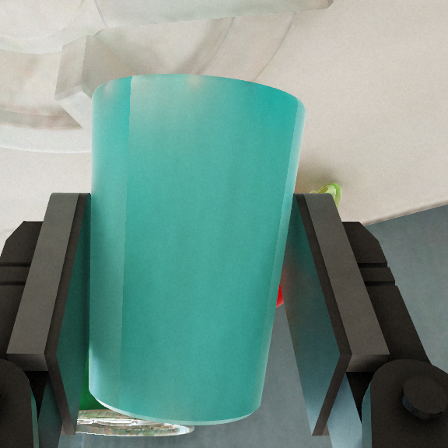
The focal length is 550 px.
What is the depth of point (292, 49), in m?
0.143
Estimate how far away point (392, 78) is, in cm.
15.2
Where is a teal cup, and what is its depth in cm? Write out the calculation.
Pixel: (172, 215)
Edge pixels: (193, 425), (199, 74)
Span in the image = √((199 − 193)² + (425 − 74)²) = 351 px
Physical span ≈ 5.6 cm
Distance from the camera = focal length × physical span / span in the image = 550 × 5.6 / 351 = 8.8 cm
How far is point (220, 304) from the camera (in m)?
0.088
